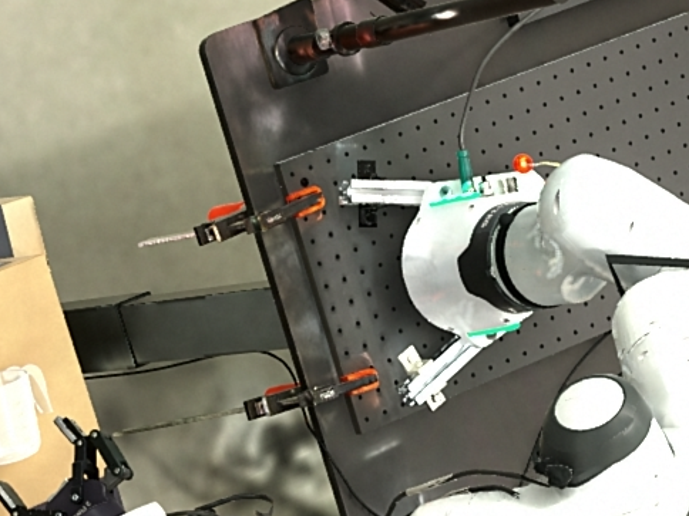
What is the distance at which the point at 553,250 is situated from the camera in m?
4.247

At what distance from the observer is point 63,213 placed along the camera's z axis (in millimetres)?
5257

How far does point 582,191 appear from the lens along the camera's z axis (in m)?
4.172

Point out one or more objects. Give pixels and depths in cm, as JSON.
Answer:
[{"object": "clear plastic measuring cup", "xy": [0, 404], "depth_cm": 428.4}]

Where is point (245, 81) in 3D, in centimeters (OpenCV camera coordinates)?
(-10.6, -19.0, 446.3)

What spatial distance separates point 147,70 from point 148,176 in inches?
5.45

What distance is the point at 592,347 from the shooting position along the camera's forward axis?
15.412 ft

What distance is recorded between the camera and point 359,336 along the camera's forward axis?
4506 mm

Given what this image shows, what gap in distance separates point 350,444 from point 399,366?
10.3cm

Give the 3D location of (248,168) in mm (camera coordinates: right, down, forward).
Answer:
(-103, -96, 4456)

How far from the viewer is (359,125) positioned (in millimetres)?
4543

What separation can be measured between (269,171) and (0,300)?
328mm

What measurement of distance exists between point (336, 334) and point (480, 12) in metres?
0.468

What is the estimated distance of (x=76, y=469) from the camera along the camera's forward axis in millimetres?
4194

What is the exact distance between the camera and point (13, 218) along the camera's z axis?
4.522 meters
